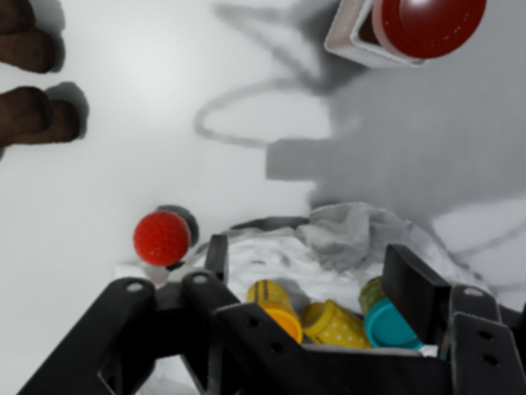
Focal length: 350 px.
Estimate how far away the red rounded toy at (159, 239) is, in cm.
27.8
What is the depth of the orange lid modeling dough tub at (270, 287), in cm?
30.6
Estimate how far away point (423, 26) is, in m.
0.15
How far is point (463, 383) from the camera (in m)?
0.06
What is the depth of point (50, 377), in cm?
6.5
